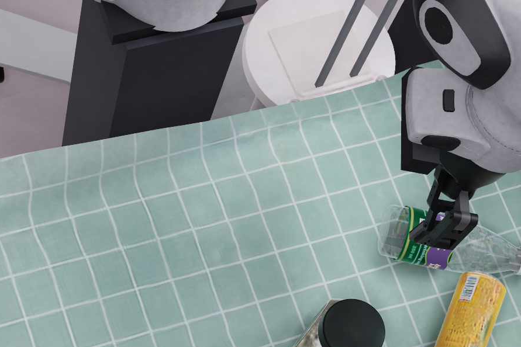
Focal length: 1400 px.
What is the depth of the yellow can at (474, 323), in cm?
142.9
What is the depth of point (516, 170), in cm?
120.6
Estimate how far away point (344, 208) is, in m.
1.513
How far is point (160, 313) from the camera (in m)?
1.430
